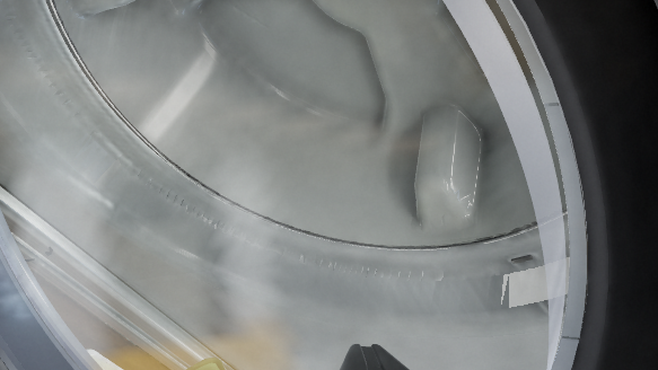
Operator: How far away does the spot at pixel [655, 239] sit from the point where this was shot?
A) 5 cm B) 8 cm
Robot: B) 8 cm
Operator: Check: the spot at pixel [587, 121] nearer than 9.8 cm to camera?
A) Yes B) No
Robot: A) Yes
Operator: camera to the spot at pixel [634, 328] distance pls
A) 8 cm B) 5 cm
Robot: A) 8 cm
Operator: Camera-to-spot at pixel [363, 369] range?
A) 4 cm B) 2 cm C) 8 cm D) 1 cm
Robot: C) 8 cm
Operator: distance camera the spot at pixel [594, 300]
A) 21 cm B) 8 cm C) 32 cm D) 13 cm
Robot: B) 8 cm
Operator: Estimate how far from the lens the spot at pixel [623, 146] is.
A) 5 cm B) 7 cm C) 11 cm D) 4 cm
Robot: B) 7 cm
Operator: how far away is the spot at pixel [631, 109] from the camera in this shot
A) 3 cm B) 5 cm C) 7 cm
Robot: C) 7 cm
